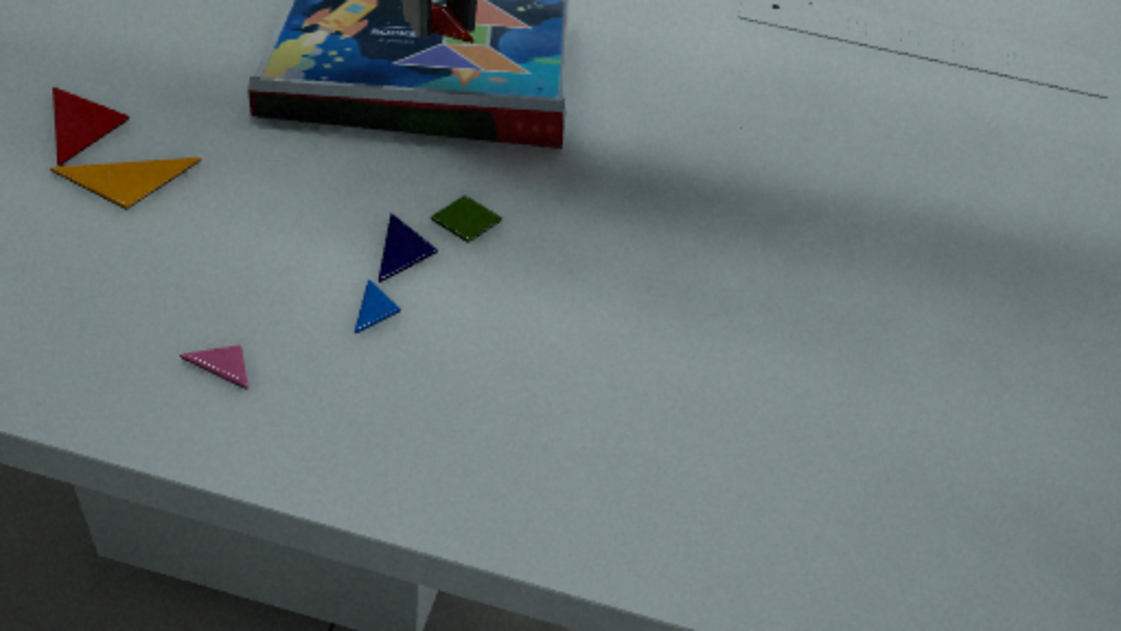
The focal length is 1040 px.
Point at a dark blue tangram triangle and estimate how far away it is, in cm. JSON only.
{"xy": [399, 246], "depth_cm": 57.2}
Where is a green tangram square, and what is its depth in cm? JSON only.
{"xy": [465, 226], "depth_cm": 59.0}
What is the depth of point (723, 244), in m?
0.61
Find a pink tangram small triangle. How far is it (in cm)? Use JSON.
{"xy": [220, 358], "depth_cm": 49.9}
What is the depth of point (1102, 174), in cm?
71.1
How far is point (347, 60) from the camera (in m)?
0.67
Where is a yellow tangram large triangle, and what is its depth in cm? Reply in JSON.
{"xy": [128, 178], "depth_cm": 58.8}
